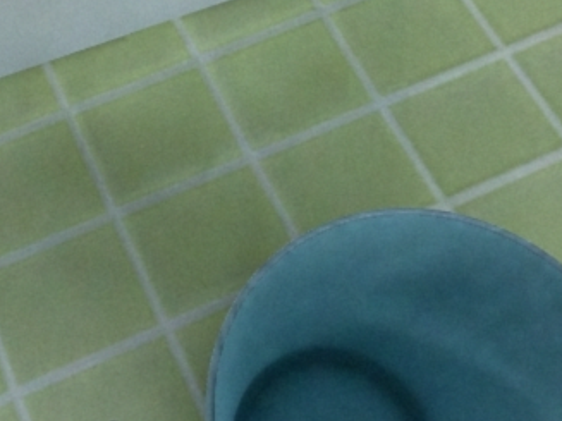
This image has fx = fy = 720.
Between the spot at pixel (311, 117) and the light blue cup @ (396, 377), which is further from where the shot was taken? the spot at pixel (311, 117)
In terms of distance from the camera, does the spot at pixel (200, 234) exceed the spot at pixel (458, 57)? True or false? false
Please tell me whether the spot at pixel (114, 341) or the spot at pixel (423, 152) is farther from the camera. the spot at pixel (423, 152)
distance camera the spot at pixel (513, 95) 257 mm
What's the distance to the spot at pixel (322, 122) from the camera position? 243 mm
